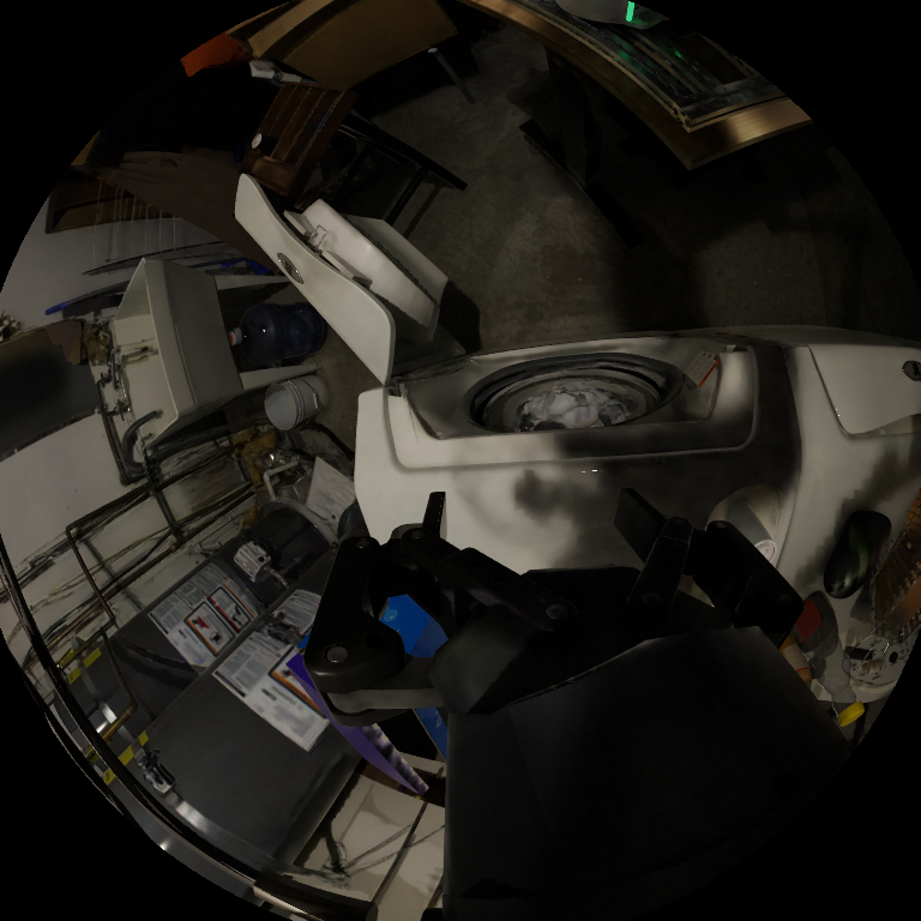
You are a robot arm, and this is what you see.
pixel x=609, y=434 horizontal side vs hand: right
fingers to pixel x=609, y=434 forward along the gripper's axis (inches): 9.4
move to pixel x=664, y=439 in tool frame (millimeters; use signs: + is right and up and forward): (220, -21, 209)
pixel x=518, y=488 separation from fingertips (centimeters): 26.5
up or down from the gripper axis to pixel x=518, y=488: down
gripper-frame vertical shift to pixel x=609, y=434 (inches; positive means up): -1.0
